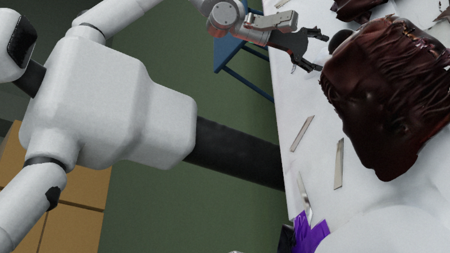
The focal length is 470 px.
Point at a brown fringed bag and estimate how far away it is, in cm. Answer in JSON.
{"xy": [427, 86], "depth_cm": 80.1}
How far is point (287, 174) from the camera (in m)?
1.144
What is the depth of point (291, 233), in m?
1.064
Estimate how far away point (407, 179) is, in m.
0.848
